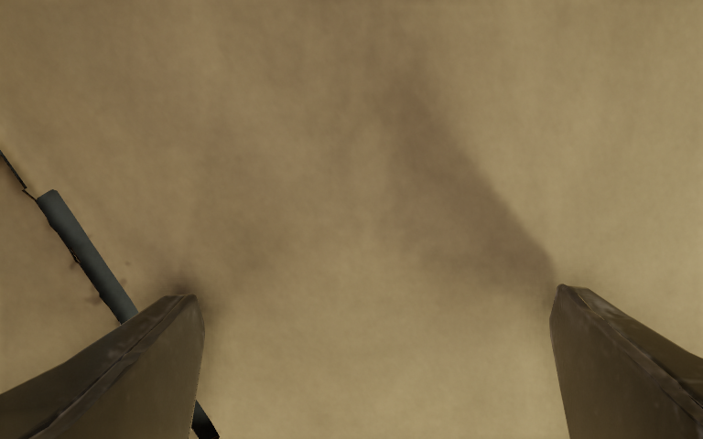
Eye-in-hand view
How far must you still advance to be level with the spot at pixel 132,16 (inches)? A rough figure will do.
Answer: 1 inch
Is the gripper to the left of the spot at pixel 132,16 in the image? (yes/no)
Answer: No
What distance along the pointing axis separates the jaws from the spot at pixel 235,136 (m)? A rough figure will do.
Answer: 0.02 meters
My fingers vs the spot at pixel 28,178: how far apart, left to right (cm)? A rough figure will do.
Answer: Left: 6 centimeters
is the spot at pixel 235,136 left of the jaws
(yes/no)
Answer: Yes
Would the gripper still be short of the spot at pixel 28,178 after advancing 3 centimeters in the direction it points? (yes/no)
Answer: No
